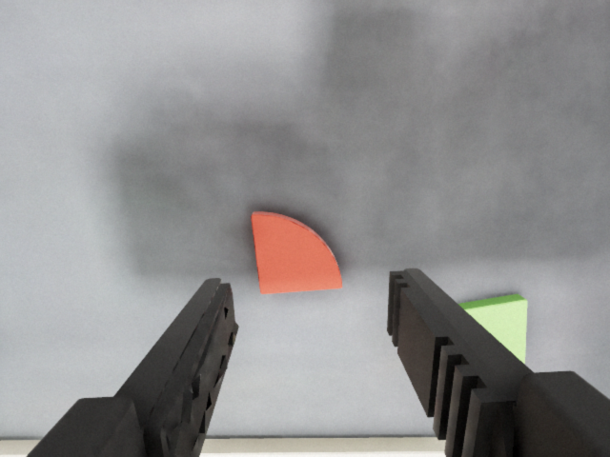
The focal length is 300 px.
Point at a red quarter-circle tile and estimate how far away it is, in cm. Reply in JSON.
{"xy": [309, 262], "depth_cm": 9.2}
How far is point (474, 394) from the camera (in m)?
0.036
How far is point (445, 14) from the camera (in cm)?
7.9
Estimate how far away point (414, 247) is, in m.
0.097
